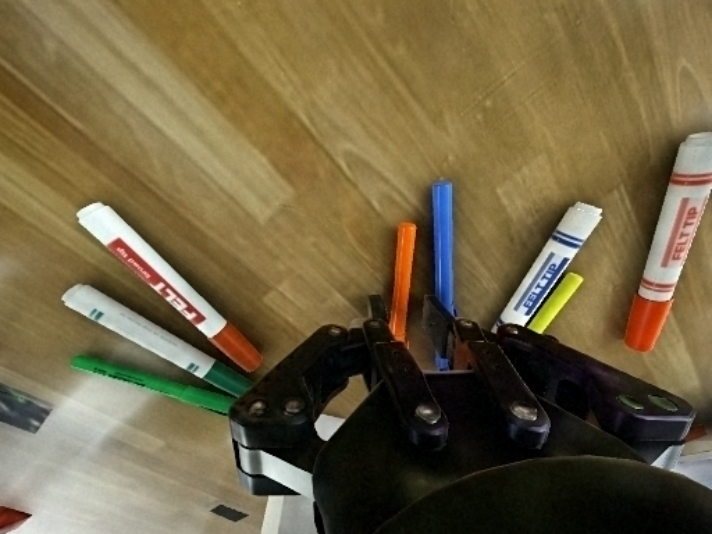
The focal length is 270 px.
Between the blue marker at (444, 294) and the surface at (184, 11), the one more in the foreground is the surface at (184, 11).
The distance between the lens and the red capped white marker at (134, 255) is 14.4 centimeters.
The green capped white marker at (123, 321) lies at roughly 16.6 centimeters from the camera.
Measured from the camera, the orange capped white marker at (669, 232) is 14.6 centimeters away.
distance from the blue marker at (444, 294) to the green capped white marker at (123, 321) is roughly 19.7 centimeters
The distance between the lens and the surface at (284, 199) is 14.5 centimeters.
Comparing how far the surface at (441, 185) and the surface at (309, 363) are from the camera, the farther is the surface at (441, 185).
